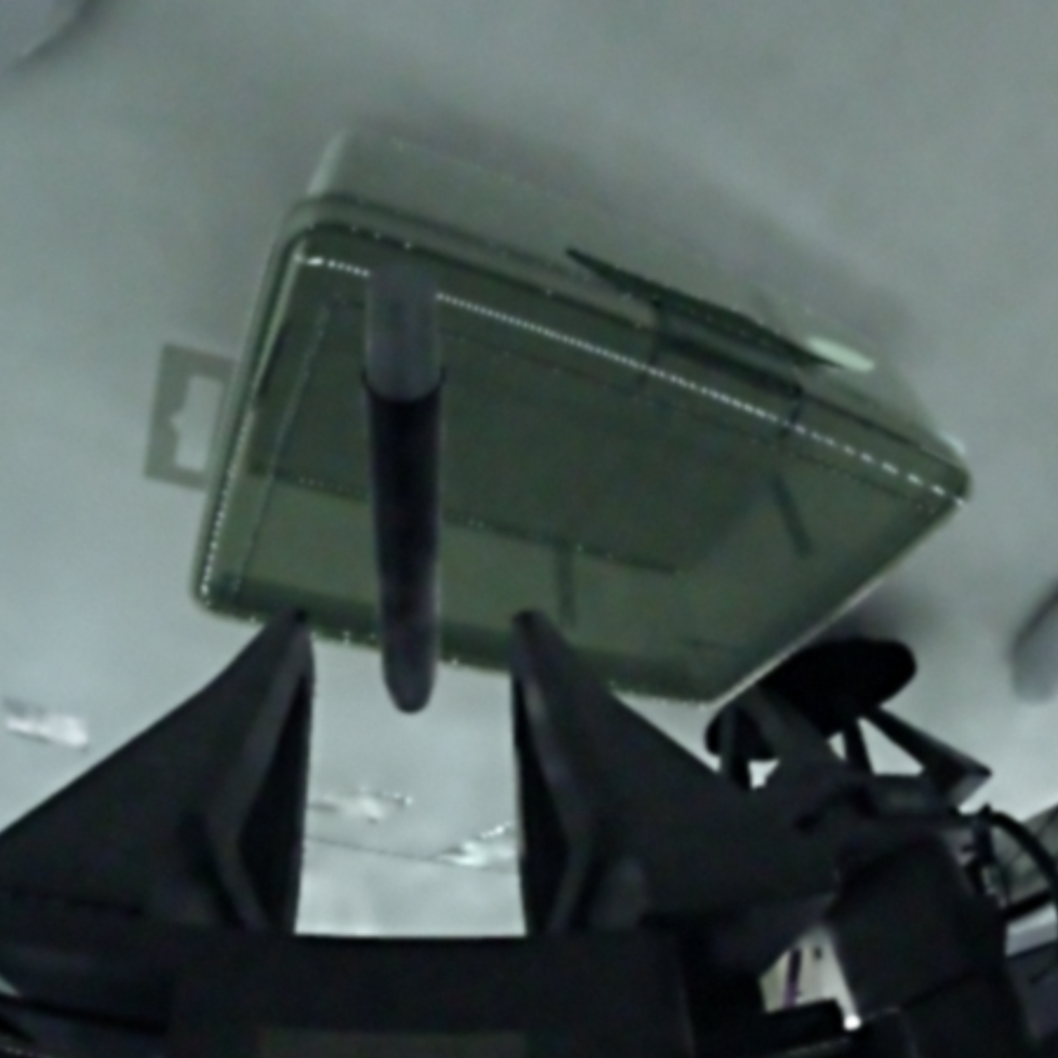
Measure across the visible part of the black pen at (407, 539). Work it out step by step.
Physical span ≈ 1.2 cm
Opposite edges: (373, 539), (439, 539)
Span in pixels = 439 - 373 = 66 px
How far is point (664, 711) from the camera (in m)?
0.35
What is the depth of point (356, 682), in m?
0.33
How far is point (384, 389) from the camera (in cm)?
11.6
